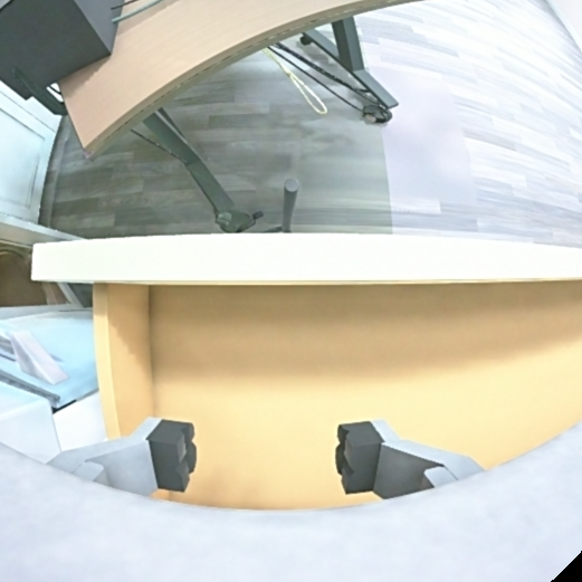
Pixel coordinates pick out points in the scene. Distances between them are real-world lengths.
[request] Tell me the distance between the spot at pixel <442, 98> and the spot at pixel <303, 388>.
[reply] Approx. 1467 millimetres
[request] Measure how much further back the spot at pixel <442, 98> is relative to the spot at pixel <177, 30>.
[reply] Approx. 811 millimetres
[request] What's the spatial distance between the spot at pixel <352, 219> and the spot at pixel <471, 159>?
[reply] Approx. 690 millimetres
[request] From this vantage point, how far off is the spot at pixel <471, 159>?
[reply] Approx. 1016 millimetres
[request] Estimate the distance from the camera to the spot at pixel <303, 388>.
[reply] Approx. 183 millimetres
[request] Distance, the spot at pixel <398, 221> to the spot at pixel <72, 153>?
[reply] Approx. 1460 millimetres
[request] Work out how far the spot at pixel <398, 221> is from the camera's viewpoint.
[reply] Approx. 997 millimetres
